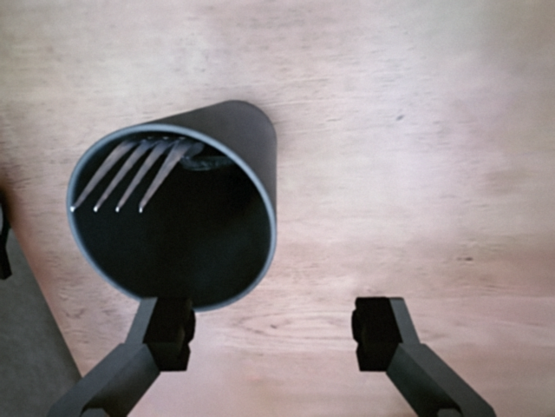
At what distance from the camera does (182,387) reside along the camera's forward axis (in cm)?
41.7

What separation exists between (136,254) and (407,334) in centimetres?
13.1

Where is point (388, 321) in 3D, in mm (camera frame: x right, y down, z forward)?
(33, 33, 97)

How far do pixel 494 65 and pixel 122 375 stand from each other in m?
0.298

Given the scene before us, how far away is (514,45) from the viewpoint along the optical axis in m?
0.237

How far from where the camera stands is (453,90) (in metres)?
0.252

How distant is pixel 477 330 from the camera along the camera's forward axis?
1.146 feet

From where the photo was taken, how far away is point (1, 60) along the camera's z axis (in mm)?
262

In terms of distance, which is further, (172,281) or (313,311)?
(313,311)

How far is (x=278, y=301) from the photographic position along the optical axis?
0.348 metres

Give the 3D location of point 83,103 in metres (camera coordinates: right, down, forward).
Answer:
(-0.162, -0.088, 0.273)

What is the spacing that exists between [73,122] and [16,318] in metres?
1.584

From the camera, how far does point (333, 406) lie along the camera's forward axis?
41.4cm

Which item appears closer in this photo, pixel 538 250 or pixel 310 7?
pixel 310 7

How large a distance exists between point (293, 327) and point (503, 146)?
0.875ft

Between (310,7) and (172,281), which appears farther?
(310,7)

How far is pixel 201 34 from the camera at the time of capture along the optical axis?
0.246 metres
